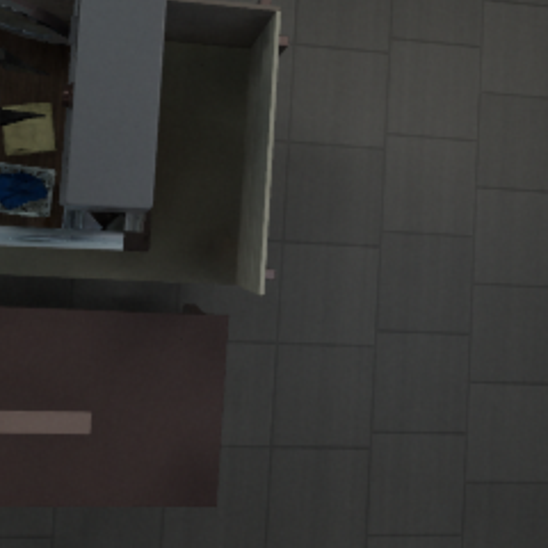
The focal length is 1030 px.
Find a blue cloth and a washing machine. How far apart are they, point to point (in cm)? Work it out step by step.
Blue cloth: pixel (23, 183), depth ≈ 213.0 cm
Washing machine: pixel (126, 142), depth ≈ 172.2 cm
Difference across the image ≈ 31.0 cm
Depth difference = 213.0 - 172.2 = 40.8 cm
Straight-line distance = sqrt(difference across the image^2 + depth difference^2) = sqrt(31.0^2 + 40.8^2) = 51.2 cm
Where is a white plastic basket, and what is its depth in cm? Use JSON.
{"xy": [46, 174], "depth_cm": 211.6}
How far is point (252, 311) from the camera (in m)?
3.08
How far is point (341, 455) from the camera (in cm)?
309.6
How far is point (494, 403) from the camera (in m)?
3.21
